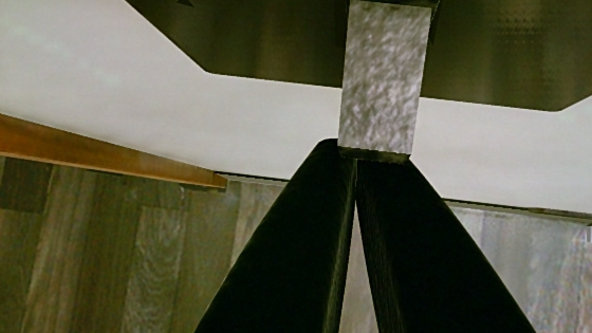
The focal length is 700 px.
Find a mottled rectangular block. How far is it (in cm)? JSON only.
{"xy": [393, 82], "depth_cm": 7.0}
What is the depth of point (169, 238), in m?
0.963
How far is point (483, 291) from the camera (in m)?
0.065
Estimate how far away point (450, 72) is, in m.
0.102
